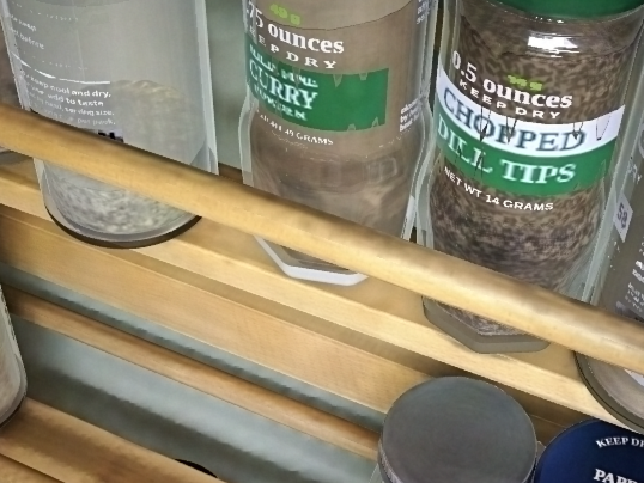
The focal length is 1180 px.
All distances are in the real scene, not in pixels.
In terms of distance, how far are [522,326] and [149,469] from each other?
0.24m

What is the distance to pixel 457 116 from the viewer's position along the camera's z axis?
0.758 ft

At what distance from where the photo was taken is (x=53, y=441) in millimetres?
444

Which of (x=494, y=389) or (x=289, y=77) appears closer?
(x=289, y=77)

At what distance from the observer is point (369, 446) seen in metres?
0.41

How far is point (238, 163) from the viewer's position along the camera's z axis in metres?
0.37

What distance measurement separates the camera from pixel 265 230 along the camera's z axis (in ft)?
0.81

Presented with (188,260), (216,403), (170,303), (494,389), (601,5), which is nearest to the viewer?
(601,5)

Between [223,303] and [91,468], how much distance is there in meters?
0.09

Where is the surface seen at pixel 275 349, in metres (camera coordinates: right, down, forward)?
(-0.016, 0.037, 0.403)

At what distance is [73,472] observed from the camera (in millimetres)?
435

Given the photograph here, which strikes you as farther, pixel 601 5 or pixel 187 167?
pixel 187 167

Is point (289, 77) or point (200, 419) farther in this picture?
point (200, 419)

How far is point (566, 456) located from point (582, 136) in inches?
4.80

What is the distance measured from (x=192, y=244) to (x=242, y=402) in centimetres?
13.5

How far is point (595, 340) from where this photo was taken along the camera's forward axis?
0.23 metres

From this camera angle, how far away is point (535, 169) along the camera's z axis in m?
0.23

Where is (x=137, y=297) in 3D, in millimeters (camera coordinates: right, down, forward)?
(-65, 20, 419)

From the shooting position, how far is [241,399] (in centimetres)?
42.4

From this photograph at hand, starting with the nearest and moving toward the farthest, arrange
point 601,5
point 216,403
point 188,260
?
point 601,5 → point 188,260 → point 216,403

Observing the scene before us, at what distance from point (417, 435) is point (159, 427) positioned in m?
0.21

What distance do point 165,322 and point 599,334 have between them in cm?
22.4

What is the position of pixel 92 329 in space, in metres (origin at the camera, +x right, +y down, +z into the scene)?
(-0.086, 0.033, 0.443)
